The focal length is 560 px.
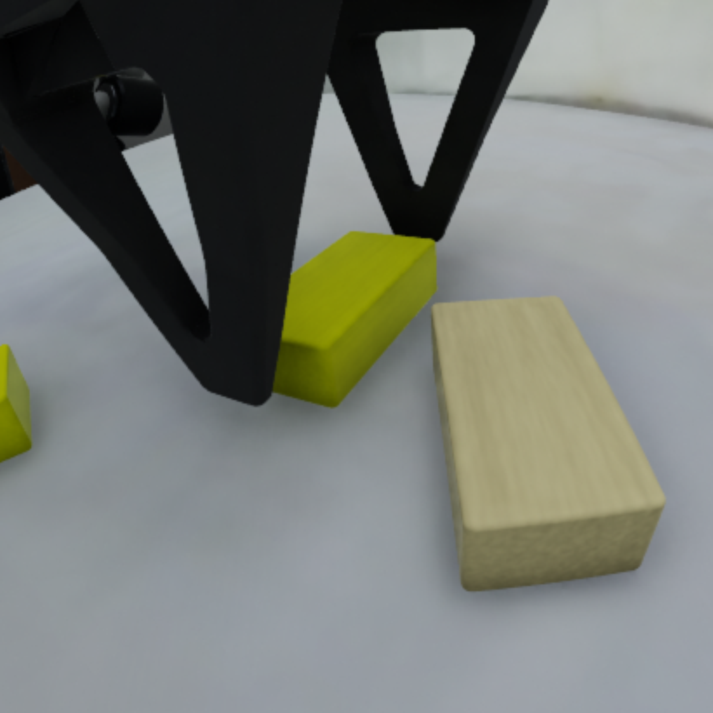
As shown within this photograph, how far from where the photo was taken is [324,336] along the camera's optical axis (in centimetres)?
10.6

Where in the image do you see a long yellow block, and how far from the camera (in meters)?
(392,279), 0.123 meters

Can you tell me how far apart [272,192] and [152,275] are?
3.4 cm

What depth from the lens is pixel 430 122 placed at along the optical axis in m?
0.37

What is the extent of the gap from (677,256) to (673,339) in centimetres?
5.4

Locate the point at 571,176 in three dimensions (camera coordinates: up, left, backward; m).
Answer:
(0.082, -0.097, -0.232)

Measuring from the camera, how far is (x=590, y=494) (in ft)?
0.21

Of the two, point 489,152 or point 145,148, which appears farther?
point 145,148

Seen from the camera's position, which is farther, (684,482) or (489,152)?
(489,152)

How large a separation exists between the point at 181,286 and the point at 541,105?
422mm

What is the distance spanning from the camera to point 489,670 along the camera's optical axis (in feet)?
0.20

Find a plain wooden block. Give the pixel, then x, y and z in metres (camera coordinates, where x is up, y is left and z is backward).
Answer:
(566,515), at (-0.020, -0.025, -0.063)

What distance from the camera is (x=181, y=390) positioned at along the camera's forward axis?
123 mm

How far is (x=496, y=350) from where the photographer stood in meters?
0.09

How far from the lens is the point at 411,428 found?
0.341ft

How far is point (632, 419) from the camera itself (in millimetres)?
97

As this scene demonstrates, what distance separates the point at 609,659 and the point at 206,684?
5.3cm

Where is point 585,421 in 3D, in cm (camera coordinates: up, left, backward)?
(-1.0, -3.3, -7.7)
